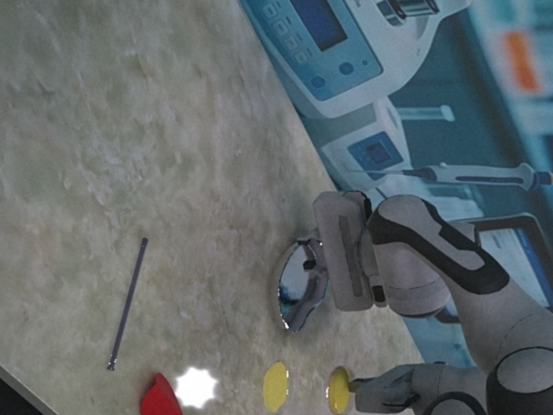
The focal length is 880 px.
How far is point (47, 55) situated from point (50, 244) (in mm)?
208

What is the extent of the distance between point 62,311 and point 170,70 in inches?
14.64

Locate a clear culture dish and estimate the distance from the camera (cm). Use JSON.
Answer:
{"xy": [335, 375], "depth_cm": 142.9}

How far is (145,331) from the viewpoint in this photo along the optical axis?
1.120m

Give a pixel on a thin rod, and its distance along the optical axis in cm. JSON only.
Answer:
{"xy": [145, 241], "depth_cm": 111.1}

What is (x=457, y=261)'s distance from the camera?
1.095m

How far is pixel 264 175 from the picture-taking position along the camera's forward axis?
140.1cm

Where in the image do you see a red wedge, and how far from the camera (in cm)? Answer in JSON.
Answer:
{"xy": [159, 396], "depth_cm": 110.8}

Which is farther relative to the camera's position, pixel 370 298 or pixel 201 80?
pixel 370 298

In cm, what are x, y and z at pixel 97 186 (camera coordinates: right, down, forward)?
(-21.3, -2.5, 104.4)

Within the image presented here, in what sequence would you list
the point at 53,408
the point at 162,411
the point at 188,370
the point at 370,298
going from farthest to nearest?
the point at 370,298 > the point at 188,370 > the point at 162,411 > the point at 53,408

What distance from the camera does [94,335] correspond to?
1.033m

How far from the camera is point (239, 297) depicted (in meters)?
1.326

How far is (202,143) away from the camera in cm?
124.5

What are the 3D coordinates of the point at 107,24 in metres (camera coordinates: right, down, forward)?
(-0.204, -0.222, 1.069)

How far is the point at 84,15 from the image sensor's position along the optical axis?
1.033 m

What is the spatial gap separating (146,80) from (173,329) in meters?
0.329

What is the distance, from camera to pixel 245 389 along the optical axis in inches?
52.50

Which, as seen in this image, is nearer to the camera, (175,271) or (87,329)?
(87,329)

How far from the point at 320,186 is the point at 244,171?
27.1 centimetres
